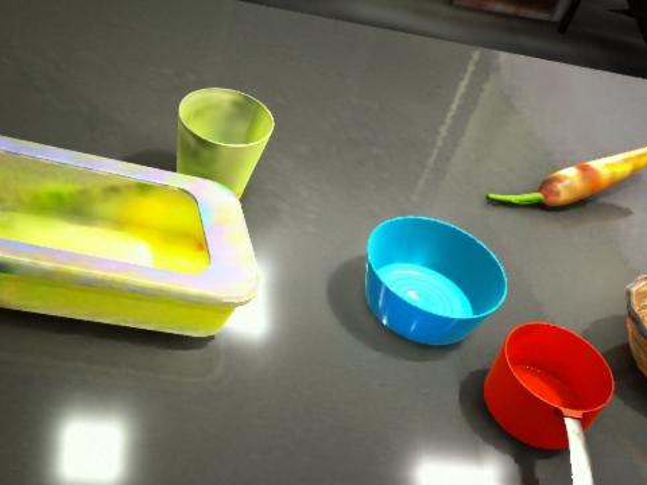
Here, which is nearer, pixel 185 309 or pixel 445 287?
pixel 185 309

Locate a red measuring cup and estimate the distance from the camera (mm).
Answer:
(551,411), 702 mm

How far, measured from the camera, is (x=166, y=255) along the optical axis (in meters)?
0.777

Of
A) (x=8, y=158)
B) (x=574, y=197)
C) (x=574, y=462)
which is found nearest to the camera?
(x=574, y=462)

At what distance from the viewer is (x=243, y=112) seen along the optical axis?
85.0cm

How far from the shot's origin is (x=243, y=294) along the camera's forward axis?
69.4 centimetres

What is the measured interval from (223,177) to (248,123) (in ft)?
0.224

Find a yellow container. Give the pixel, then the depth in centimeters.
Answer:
(14, 220), 75.9 centimeters

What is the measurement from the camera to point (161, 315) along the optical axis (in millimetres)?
702

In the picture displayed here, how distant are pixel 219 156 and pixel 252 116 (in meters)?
0.074

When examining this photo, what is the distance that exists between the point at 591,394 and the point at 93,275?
39.1cm

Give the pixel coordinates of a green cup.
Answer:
(214,151)

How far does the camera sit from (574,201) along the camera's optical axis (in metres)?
0.988

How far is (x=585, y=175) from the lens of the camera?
981 millimetres

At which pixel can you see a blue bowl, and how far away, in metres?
[417, 295], 0.821 metres

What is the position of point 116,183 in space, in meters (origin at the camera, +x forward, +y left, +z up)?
(0.768, 0.163, 0.046)

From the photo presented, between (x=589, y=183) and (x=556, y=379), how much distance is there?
26.9 cm

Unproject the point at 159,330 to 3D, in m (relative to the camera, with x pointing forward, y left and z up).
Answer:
(0.715, 0.120, -0.065)

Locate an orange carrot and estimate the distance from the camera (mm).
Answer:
[564,183], 970 mm

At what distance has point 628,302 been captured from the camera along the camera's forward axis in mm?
807

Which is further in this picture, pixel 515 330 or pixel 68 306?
pixel 515 330

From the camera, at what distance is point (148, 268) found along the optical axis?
686 mm
